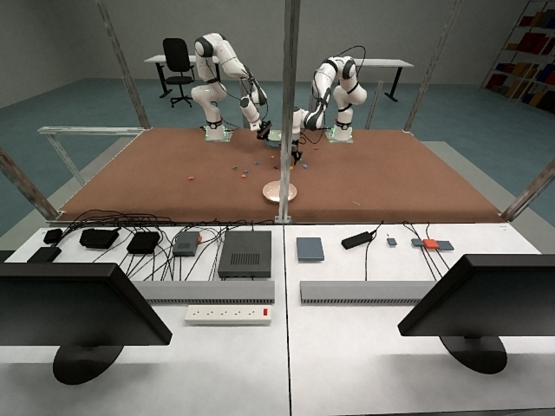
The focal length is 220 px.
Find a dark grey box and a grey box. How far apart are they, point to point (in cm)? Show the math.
Dark grey box: pixel (238, 254), depth ~ 94.6 cm
Grey box: pixel (185, 244), depth ~ 99.3 cm
Difference in the image plane ~ 24.9 cm
Depth difference = 99.3 - 94.6 = 4.7 cm
Straight-line distance = sqrt(difference in the image plane**2 + depth difference**2) = sqrt(24.9**2 + 4.7**2) = 25.3 cm
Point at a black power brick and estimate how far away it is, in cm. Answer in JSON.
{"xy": [356, 242], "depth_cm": 103.2}
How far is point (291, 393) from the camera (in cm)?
64.6
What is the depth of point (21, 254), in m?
0.992
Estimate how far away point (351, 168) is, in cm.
155.1
